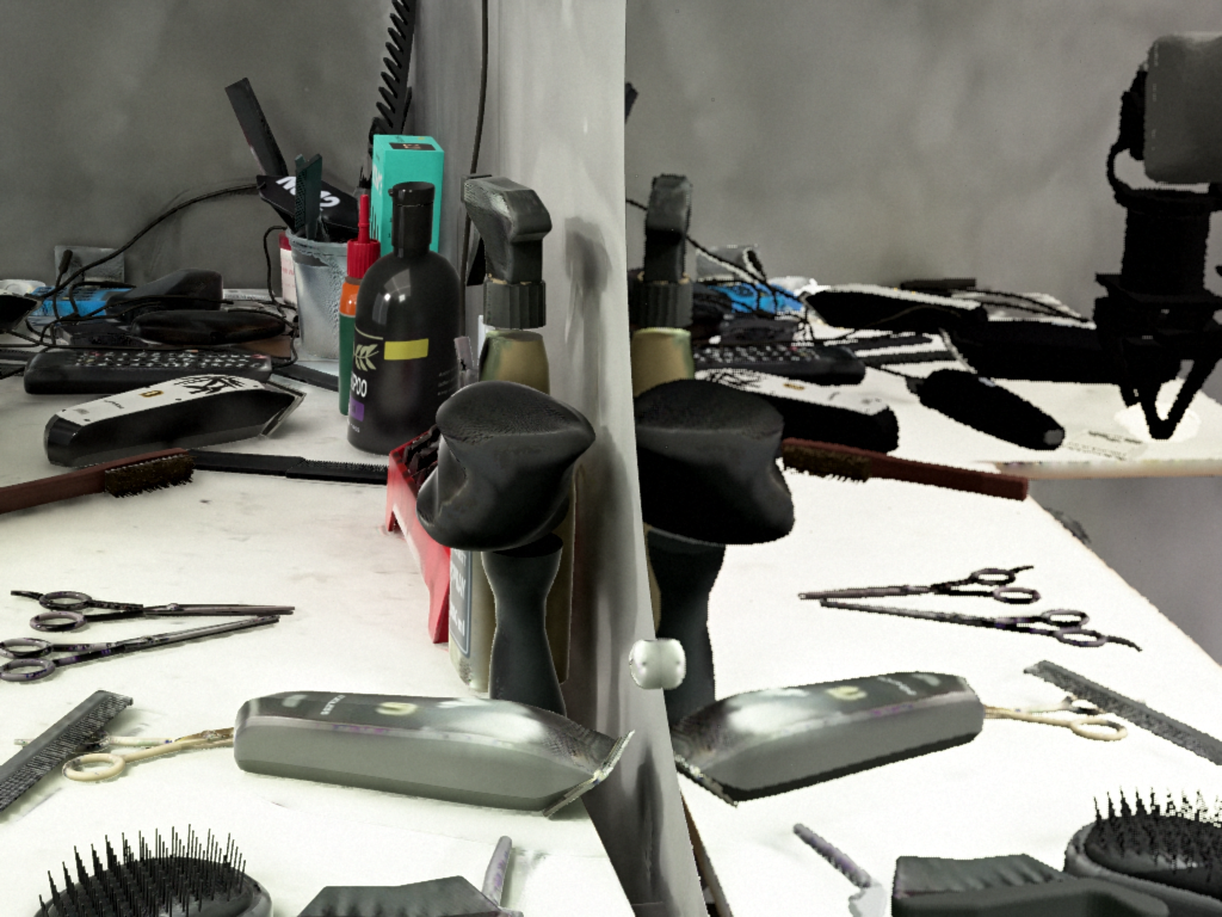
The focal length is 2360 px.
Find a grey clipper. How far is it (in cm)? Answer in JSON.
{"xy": [412, 748], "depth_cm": 103.2}
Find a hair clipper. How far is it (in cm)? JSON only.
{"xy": [245, 402], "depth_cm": 158.5}
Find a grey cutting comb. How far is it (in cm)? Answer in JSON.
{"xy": [50, 755], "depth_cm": 106.1}
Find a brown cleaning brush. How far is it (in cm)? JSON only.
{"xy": [96, 479], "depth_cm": 146.3}
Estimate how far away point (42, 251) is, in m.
2.007
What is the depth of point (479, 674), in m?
1.166
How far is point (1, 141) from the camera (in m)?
1.974
